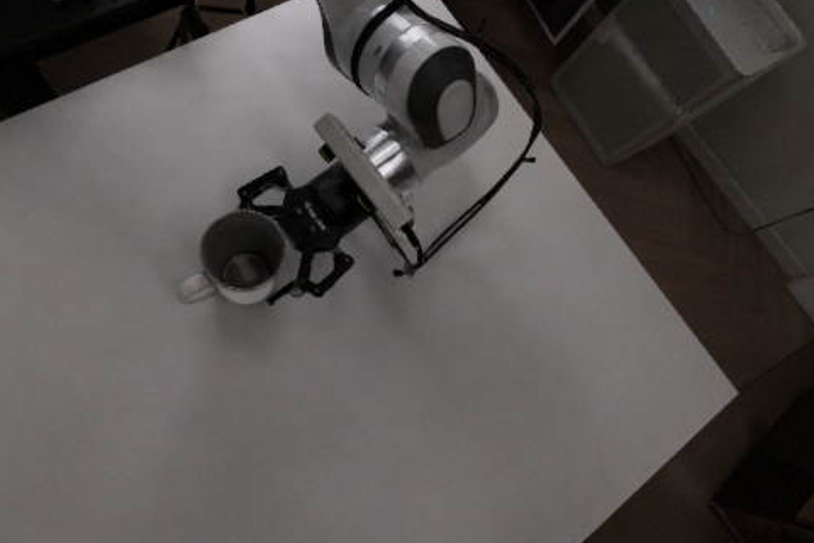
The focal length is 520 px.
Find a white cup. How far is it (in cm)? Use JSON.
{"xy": [229, 268], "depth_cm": 61.9}
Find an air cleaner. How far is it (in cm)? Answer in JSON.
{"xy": [713, 29], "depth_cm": 120.7}
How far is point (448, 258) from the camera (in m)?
0.68
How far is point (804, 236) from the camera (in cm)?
156.3
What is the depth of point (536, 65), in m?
1.74
